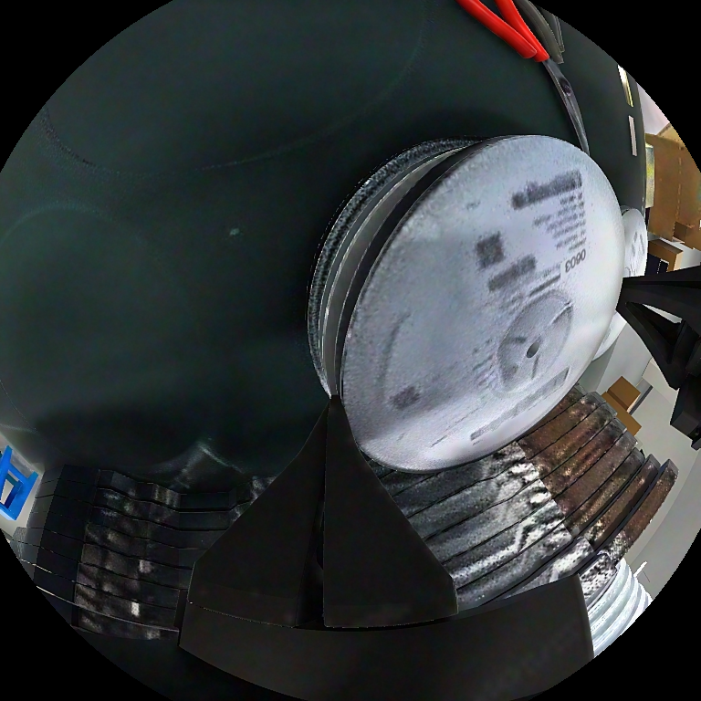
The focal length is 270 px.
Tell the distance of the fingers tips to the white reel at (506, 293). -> 75 mm.
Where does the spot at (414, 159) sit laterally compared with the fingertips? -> 29 mm right.
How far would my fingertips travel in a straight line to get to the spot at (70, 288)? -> 150 mm.
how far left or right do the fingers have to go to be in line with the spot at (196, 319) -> 69 mm left.
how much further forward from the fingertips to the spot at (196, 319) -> 34 mm.
